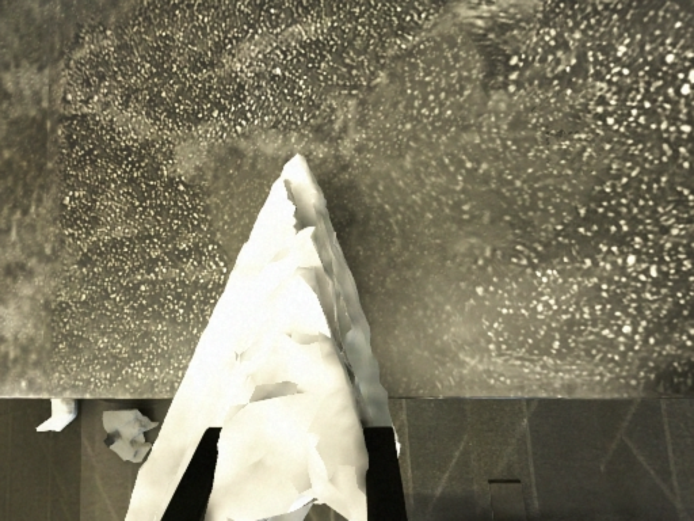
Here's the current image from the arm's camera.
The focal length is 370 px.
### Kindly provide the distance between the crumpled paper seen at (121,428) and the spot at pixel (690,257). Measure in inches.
approximately 56.5 inches

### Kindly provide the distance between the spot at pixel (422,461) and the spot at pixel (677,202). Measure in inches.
approximately 39.6 inches

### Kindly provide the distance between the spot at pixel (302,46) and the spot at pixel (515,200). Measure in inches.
approximately 6.1 inches

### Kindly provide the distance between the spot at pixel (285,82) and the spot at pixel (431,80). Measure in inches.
approximately 3.5 inches

